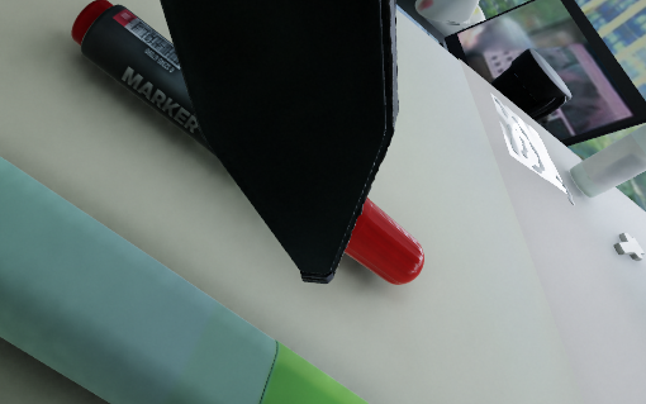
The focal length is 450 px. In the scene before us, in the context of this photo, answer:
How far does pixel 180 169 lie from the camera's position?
0.415 ft

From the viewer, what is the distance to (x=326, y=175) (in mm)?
62

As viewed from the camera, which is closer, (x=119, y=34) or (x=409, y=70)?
(x=119, y=34)

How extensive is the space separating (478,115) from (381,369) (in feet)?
0.818

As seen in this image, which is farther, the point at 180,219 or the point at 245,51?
the point at 180,219

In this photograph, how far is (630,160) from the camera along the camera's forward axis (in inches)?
14.73

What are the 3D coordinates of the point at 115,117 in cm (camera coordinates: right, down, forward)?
(-5.7, -2.4, 12.1)

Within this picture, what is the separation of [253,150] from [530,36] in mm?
840

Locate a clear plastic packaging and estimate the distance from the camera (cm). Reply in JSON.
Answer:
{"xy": [512, 127], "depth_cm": 37.4}

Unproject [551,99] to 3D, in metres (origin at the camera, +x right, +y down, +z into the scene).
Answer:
(0.260, -0.118, 0.510)

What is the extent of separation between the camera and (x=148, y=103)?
0.123m

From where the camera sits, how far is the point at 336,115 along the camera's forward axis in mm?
56

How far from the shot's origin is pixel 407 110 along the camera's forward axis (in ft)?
0.834

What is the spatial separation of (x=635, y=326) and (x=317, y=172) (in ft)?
1.088

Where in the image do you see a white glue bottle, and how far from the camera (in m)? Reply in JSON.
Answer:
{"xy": [594, 174], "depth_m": 0.393}

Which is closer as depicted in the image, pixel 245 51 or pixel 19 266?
pixel 245 51

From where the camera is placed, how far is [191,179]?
0.417 ft

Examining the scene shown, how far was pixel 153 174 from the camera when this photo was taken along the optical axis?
0.120 metres

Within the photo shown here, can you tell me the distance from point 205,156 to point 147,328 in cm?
6.4
